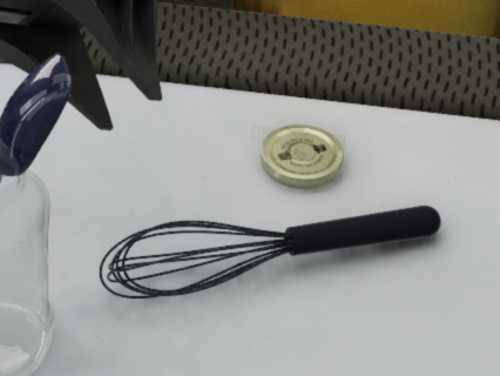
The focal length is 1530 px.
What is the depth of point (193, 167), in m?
1.207
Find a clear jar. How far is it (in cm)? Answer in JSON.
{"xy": [4, 240], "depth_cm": 94.7}
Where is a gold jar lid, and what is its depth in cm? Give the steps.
Location: (284, 150)
Edge pixels: (260, 156), (343, 156)
Apparent span = 343 - 260 = 83 px
Physical span ≈ 6.6 cm
Depth = focal length · physical span / apparent span = 1530 · 6.6 / 83 = 121.7 cm
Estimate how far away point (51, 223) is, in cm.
115.5
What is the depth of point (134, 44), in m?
1.030
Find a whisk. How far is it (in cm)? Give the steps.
Location: (304, 243)
Edge pixels: (99, 269), (441, 220)
Apparent span = √((441 - 99)² + (269 - 220)²) = 345 px
Physical span ≈ 26.1 cm
Depth = focal length · physical span / apparent span = 1530 · 26.1 / 345 = 115.7 cm
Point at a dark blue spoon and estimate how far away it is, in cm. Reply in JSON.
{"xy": [22, 126], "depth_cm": 92.5}
